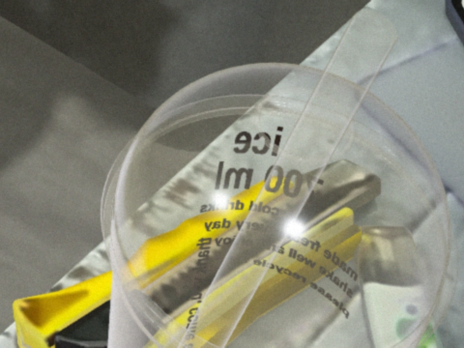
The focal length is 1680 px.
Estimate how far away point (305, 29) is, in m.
1.034
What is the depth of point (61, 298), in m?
0.571
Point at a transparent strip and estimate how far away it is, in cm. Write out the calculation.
Position in the image: (335, 108)
Edges: (321, 76), (363, 98)
Size in pixels = sqrt((363 - 321)^2 + (98 - 76)^2) = 47 px
Actual size: about 1.1 cm
Distance from the camera = focal length * actual size / size in pixels = 1680 * 1.1 / 47 = 39.3 cm
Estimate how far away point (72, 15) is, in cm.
101.2
